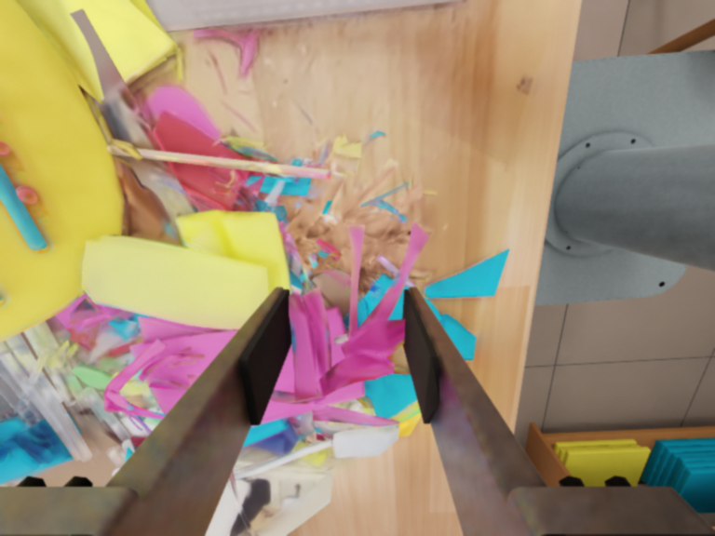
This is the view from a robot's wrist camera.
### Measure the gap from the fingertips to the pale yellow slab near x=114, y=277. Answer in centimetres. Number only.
15.6

